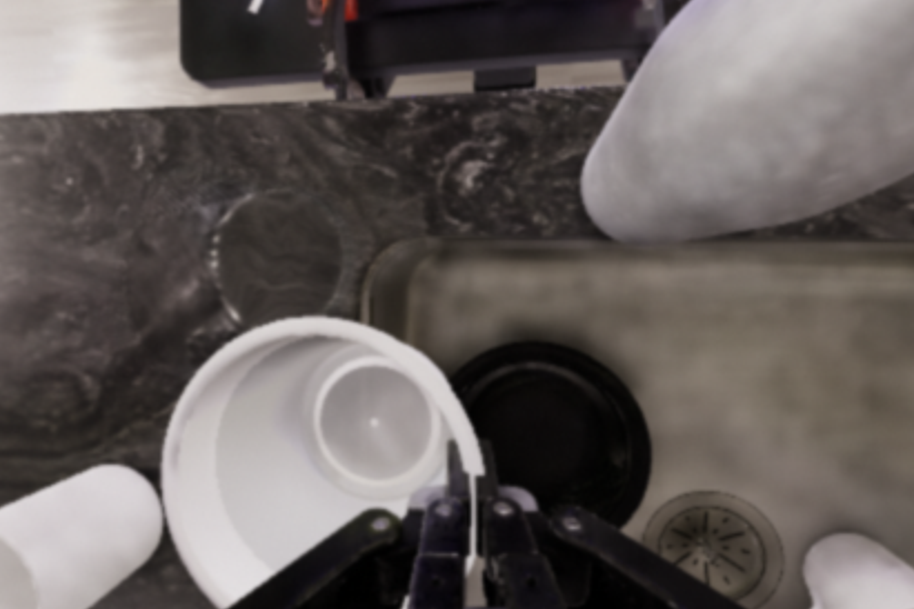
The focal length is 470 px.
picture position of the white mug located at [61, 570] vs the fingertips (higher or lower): lower
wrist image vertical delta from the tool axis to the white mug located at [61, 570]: down by 97 mm
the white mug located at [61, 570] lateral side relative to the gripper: left
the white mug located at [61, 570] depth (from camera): 251 mm
